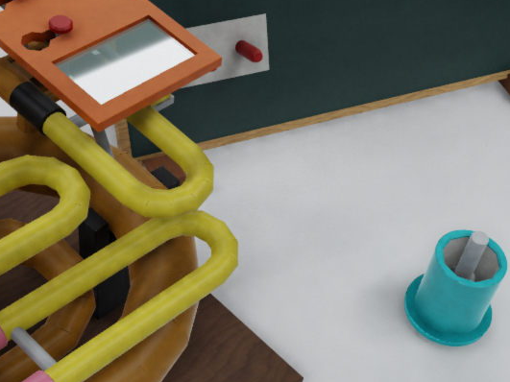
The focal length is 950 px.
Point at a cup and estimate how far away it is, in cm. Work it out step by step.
Position in the image: (458, 313)
Edges: (423, 274), (490, 301)
Apparent size = √((490 − 423)² + (301 − 274)²) = 72 px
Physical size ≈ 4.1 cm
Depth = focal length × physical size ÷ apparent size = 950 × 4.1 ÷ 72 = 54.1 cm
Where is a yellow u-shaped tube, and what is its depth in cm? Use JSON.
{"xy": [191, 164], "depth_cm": 41.2}
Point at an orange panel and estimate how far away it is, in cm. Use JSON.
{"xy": [104, 83], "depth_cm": 39.3}
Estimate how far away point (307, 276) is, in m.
0.580
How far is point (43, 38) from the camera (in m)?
0.406
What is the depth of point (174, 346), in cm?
42.4
